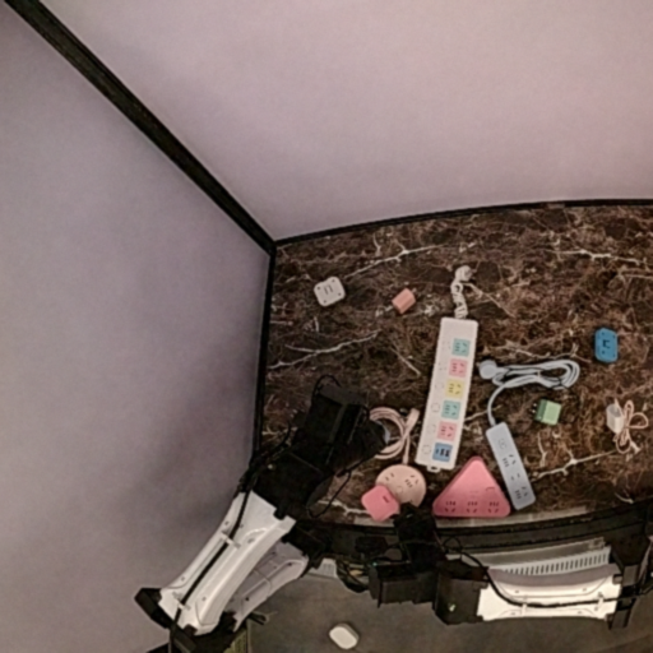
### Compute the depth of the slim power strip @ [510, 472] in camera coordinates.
52.5 centimeters.

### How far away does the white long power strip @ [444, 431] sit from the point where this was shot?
59.6 centimeters.

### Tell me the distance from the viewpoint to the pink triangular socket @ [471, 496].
52.9 centimeters.

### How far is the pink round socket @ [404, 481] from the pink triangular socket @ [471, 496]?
13.3 centimeters.

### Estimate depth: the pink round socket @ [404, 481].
59.3 centimeters.

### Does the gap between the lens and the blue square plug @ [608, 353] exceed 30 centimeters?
Yes.

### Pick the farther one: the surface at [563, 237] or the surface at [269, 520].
The surface at [563, 237].

